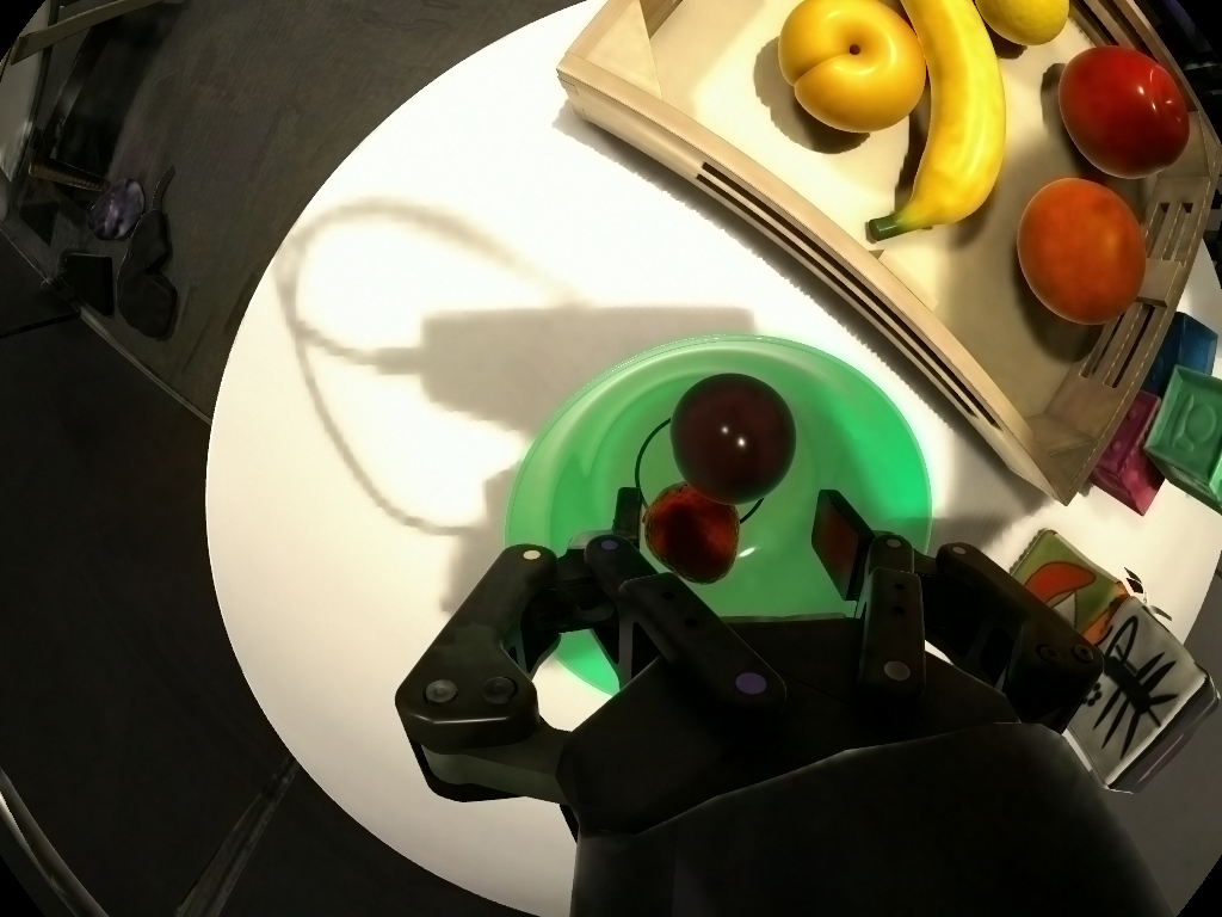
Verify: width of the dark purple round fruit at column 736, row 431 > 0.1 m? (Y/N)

N.

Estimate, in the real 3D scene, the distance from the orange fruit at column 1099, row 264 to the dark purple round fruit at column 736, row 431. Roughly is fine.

Approx. 0.18 m.

